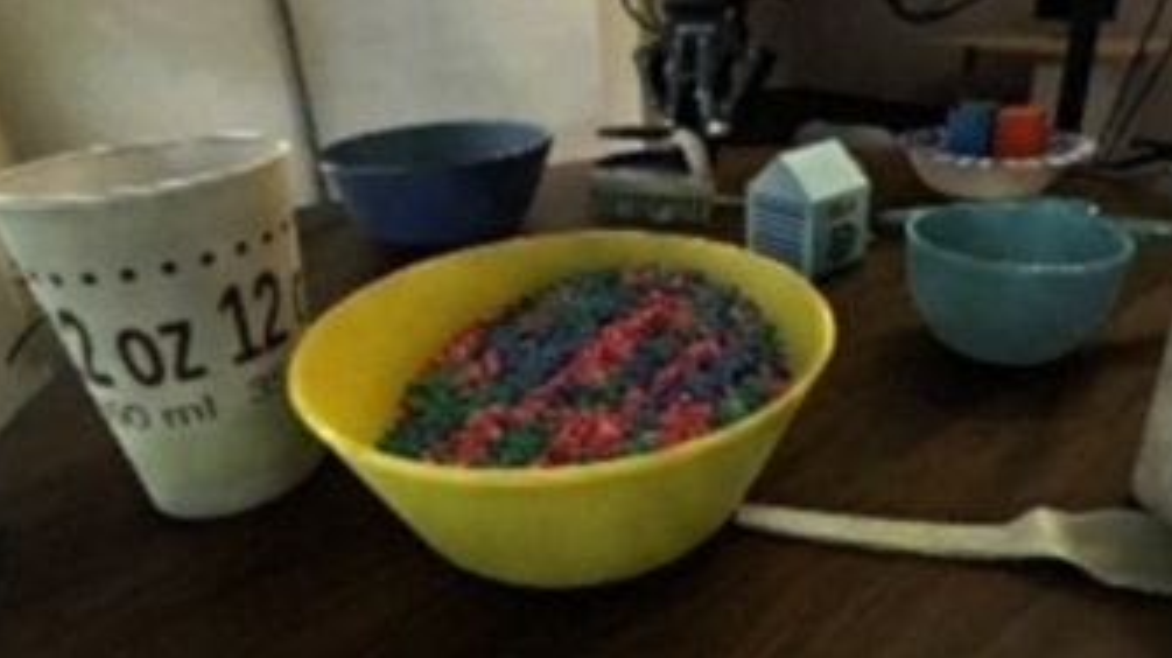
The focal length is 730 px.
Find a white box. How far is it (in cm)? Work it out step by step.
Location: (802, 201)
Edges: (748, 213), (866, 213)
Apparent size = 866 - 748 = 118 px
Physical size ≈ 6.8 cm
Distance = focal length × physical size / apparent size = 730 × 6.8 / 118 = 42.1 cm
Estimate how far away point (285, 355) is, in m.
0.257
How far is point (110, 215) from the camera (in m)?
0.205
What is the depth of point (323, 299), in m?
0.443
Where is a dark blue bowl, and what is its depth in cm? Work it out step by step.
Location: (453, 180)
Edges: (336, 191), (541, 175)
Apparent size = √((541 - 336)² + (191 - 175)²) = 206 px
Physical size ≈ 14.0 cm
Distance = focal length × physical size / apparent size = 730 × 14.0 / 206 = 49.6 cm
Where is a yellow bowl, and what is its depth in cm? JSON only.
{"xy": [481, 519], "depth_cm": 18.5}
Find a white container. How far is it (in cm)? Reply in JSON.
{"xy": [180, 288], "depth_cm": 22.1}
